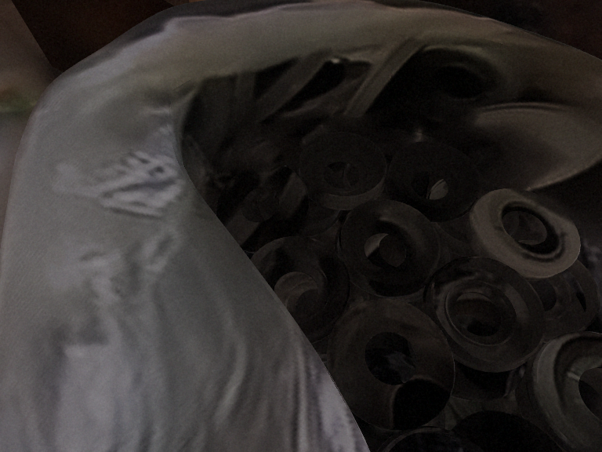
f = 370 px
Question: Between point <434, 234> and point <335, 399>, what's the distance? (in meters) Use a full sentence.
Answer: From point <434, 234> to point <335, 399> it is 0.299 metres.

Question: Does the gap between the lens and the thick dark ring seen at <439, 365> exceed 0.8 metres?
Answer: no

Question: Tell me the distance from the camera to point <335, 399>. (in meters) Use a full sentence.
Answer: The depth of point <335, 399> is 0.226 metres.

Question: Estimate the distance from the camera to point <434, 234>. (in meters) Use a full sentence.
Answer: Looking through the camera, point <434, 234> is about 0.468 metres away.

Question: the depth at point <601, 387>? (in meters) Use a full sentence.
Answer: The camera is separated from point <601, 387> by 0.412 metres.

Question: What depth would a depth sensor at the camera report for point <392, 320>? (in meters) Use a full sentence.
Answer: Point <392, 320> appears at a camera distance of 0.405 metres.

